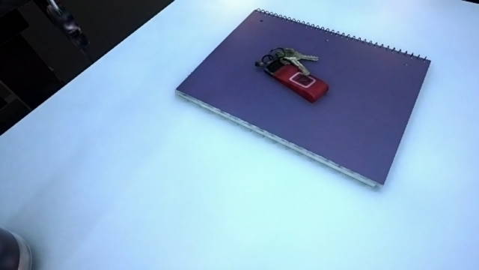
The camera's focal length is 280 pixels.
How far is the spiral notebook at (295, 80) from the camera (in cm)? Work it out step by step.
Physical size ≈ 26.5 cm
Edge pixels: (213, 49), (407, 124)
Size in the image = √((407 - 213)² + (124 - 49)²) = 208 px
Distance from the camera = focal length · physical size / size in the image = 280 · 26.5 / 208 = 35.7 cm
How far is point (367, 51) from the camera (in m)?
0.380
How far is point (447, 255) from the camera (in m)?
0.244
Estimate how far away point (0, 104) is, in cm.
128.9
